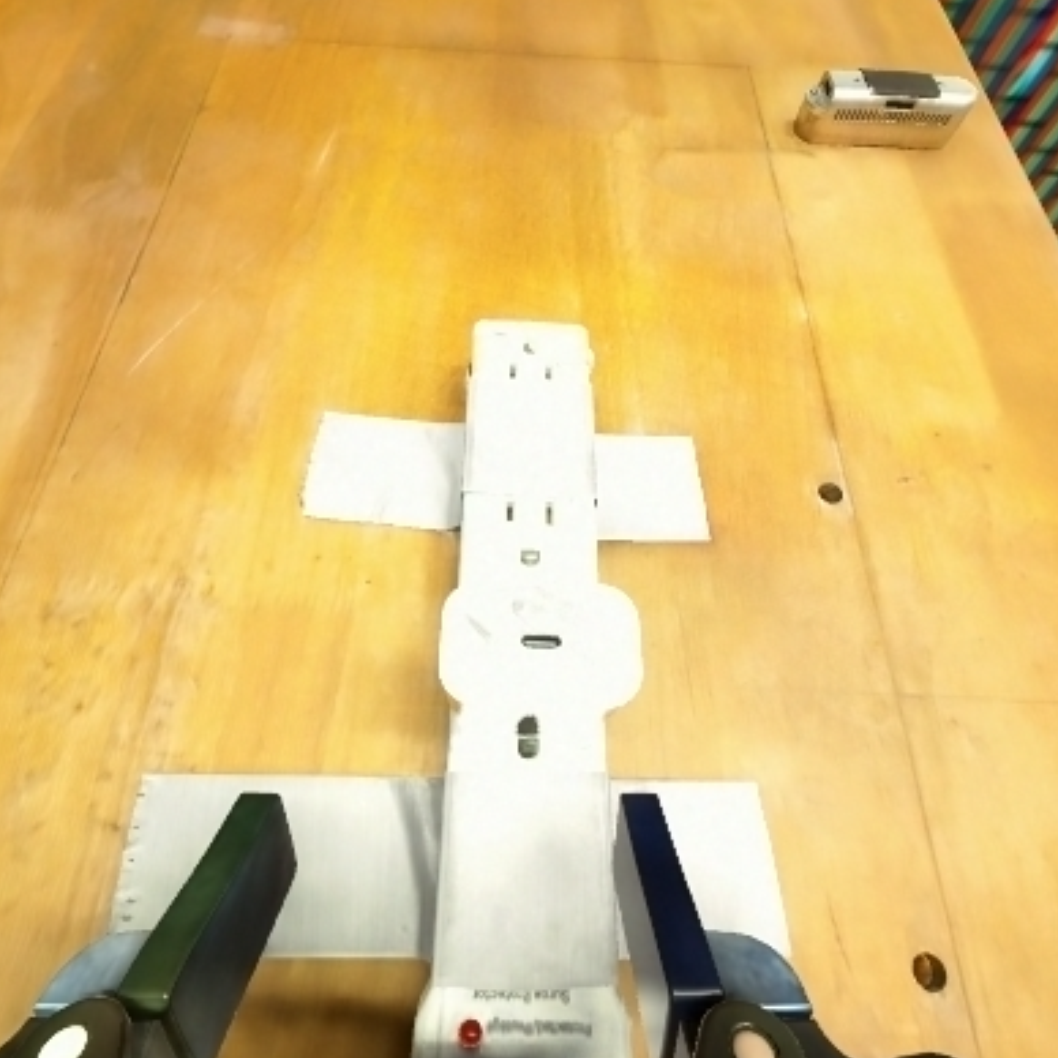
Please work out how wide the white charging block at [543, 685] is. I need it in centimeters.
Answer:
4.1 centimeters.
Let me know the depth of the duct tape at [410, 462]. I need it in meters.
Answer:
0.210 meters.
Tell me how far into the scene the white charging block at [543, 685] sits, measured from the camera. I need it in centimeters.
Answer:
11.0 centimeters.
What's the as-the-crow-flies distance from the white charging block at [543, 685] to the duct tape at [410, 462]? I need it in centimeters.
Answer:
13.0 centimeters.
